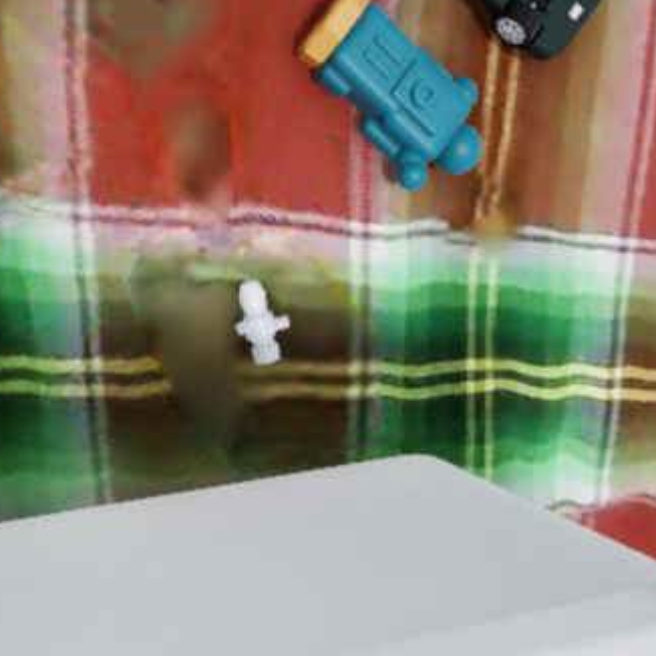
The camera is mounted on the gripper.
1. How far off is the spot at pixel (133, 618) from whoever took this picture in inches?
4.9
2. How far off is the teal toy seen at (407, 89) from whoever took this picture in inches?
7.7
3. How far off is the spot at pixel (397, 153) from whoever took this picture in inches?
8.1
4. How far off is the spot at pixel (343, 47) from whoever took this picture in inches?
7.6
